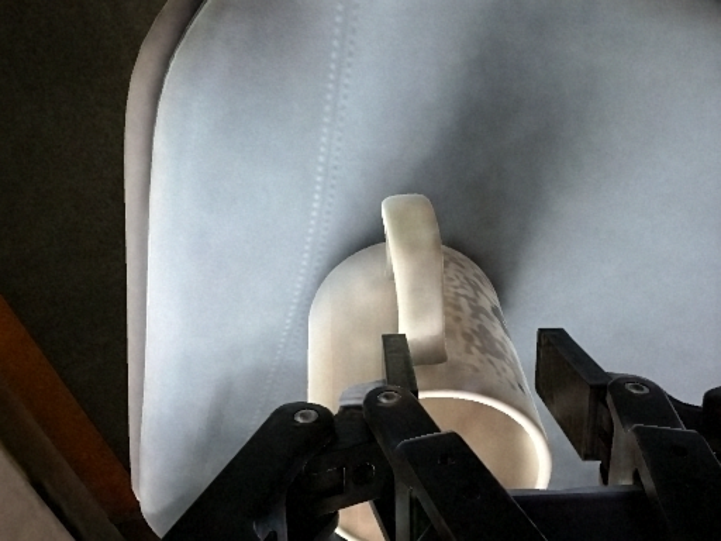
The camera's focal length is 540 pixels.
Operator: Depth estimate for the spot at pixel (651, 164), please. Report lengths in inches. Reply in plain English.
Robot: The spot at pixel (651, 164) has a depth from the camera of 9.5 inches.
Operator: What distance is the spot at pixel (31, 414) from the camera at? Report lengths in inches. Reply in plain English.
Robot: The spot at pixel (31, 414) has a depth from the camera of 45.9 inches.
Operator: does the spot at pixel (276, 412) sit further than 2 inches away from the lens
Robot: yes
Operator: Taking depth into account, what's the distance between the spot at pixel (276, 412) and the spot at pixel (542, 199)? Report lengths in inches. Reply in plain English.
Robot: The distance separating the spot at pixel (276, 412) and the spot at pixel (542, 199) is roughly 7.1 inches.
Operator: What depth does the camera see the spot at pixel (48, 285) at? Report lengths in inches. Reply in plain English.
Robot: Relative to the camera, the spot at pixel (48, 285) sits at a depth of 40.2 inches.
Operator: Report the depth value at the spot at pixel (542, 199). Report lengths in inches. Reply in plain English.
Robot: Measured from the camera, the spot at pixel (542, 199) is 9.8 inches away.
Operator: How far off is the spot at pixel (569, 159) from whoever took this picture? Report lengths in inches. Reply in plain English.
Robot: From the lens, the spot at pixel (569, 159) is about 9.6 inches away.
